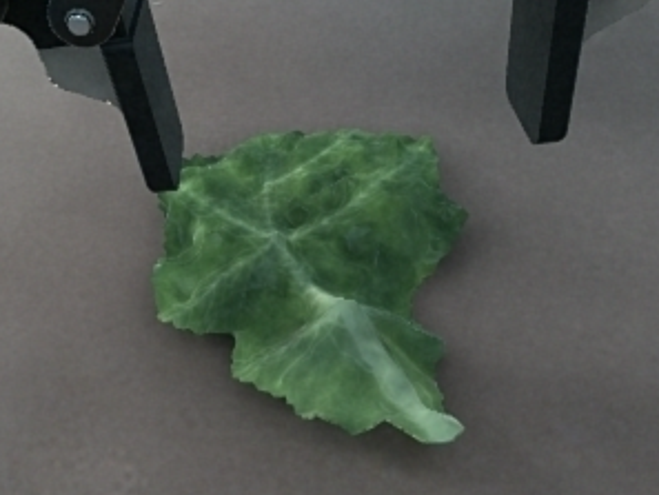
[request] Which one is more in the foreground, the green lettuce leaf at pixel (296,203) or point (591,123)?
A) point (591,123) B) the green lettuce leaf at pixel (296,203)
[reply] B
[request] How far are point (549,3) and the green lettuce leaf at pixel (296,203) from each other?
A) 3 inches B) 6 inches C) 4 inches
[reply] B
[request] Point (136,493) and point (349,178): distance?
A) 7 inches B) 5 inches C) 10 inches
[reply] B
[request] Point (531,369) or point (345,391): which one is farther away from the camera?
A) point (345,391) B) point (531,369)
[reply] B
